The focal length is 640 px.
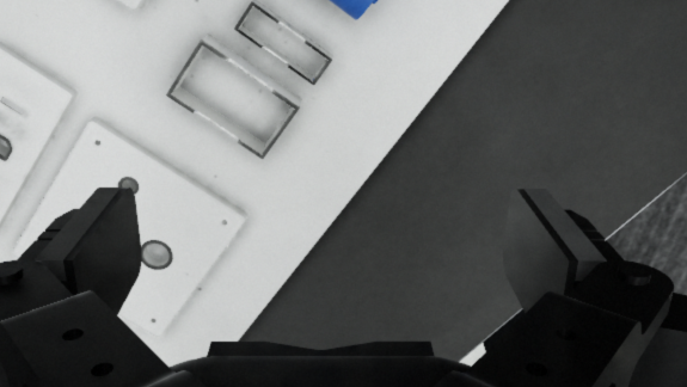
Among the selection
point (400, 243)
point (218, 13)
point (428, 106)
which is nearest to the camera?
point (218, 13)

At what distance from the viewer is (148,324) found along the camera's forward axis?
17.14 inches

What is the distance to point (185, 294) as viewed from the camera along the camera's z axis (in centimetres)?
42.6

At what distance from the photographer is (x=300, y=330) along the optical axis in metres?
0.455

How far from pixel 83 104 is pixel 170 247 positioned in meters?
0.103

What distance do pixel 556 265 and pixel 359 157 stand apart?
28.4 centimetres

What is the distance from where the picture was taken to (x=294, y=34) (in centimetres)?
36.1

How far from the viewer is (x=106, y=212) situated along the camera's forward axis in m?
0.129

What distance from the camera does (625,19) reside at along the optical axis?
1.225 ft

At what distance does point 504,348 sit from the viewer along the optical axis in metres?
0.079

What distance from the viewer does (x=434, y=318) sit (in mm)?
451

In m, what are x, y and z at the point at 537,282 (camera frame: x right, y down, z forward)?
(0.039, 0.018, 0.129)

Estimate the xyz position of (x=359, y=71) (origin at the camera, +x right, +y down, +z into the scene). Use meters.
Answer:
(0.009, -0.072, 0.379)

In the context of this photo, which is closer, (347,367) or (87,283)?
(347,367)

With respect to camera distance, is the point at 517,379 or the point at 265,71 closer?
the point at 517,379

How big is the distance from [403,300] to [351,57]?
17.2 cm

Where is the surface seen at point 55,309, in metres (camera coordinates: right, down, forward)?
(-0.038, 0.015, 0.085)

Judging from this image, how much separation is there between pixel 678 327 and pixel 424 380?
0.150 feet

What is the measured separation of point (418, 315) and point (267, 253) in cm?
11.5

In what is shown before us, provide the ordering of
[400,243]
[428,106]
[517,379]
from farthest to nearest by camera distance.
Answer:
[400,243] > [428,106] > [517,379]

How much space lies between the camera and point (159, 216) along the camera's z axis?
1.328 ft

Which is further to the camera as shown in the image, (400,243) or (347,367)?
(400,243)

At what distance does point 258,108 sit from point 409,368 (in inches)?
12.50
